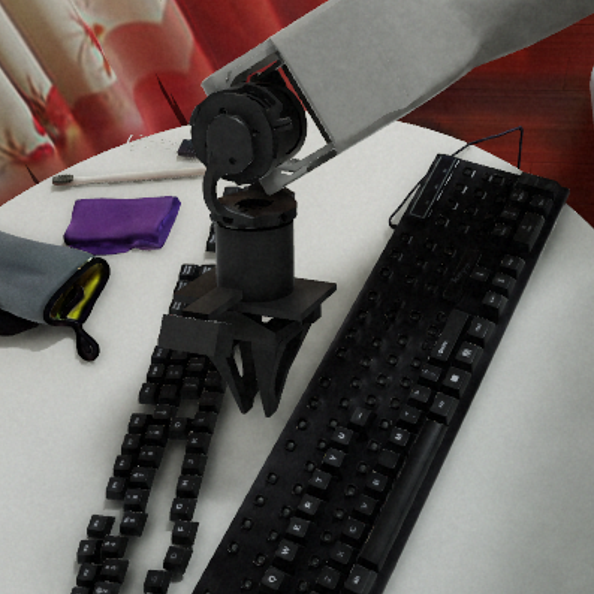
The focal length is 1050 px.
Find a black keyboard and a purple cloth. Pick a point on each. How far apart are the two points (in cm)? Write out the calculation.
Black keyboard: at (397, 323), depth ≈ 85.9 cm
Purple cloth: at (129, 217), depth ≈ 100.1 cm
Offset across the image ≈ 27.0 cm
Depth offset = 100.1 − 85.9 = 14.2 cm
Distance = √(offset across the image² + depth offset²) = √(27.0² + 14.2²) = 30.5 cm
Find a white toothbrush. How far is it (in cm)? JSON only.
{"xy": [147, 175], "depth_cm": 103.7}
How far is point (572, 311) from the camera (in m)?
0.846
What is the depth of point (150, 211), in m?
1.001
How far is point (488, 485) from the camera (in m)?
0.774
